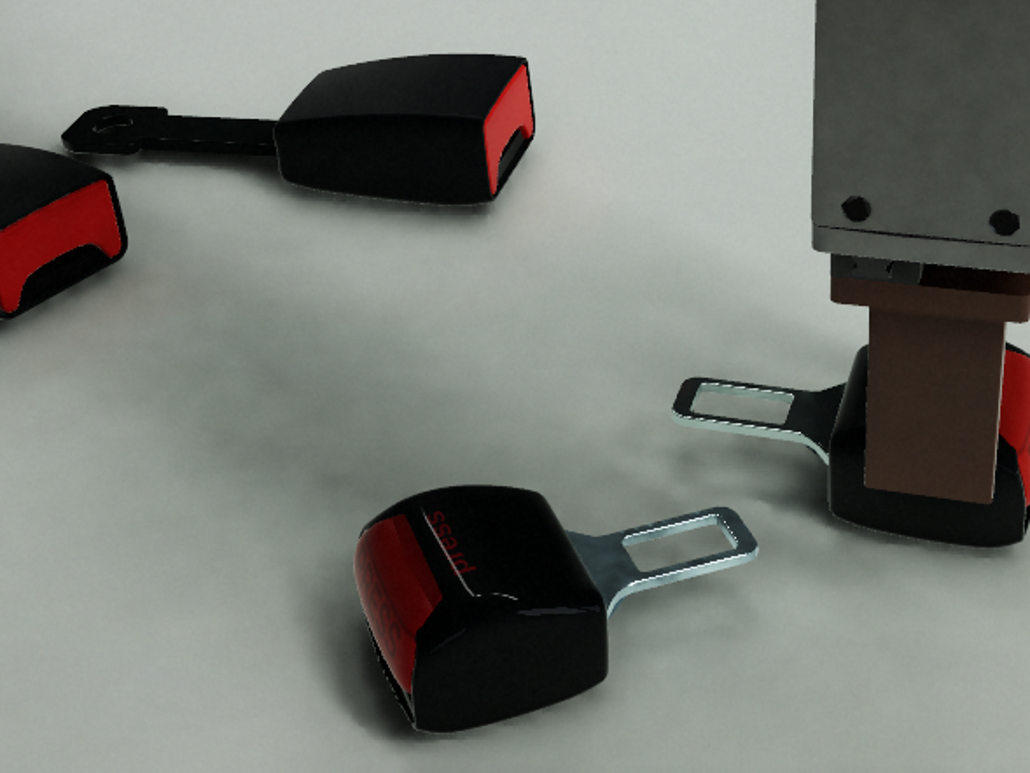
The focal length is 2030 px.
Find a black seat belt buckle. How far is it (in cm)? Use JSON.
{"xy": [361, 147], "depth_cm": 62.8}
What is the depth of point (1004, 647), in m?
0.439
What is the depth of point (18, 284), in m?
0.589
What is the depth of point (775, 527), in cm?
48.2
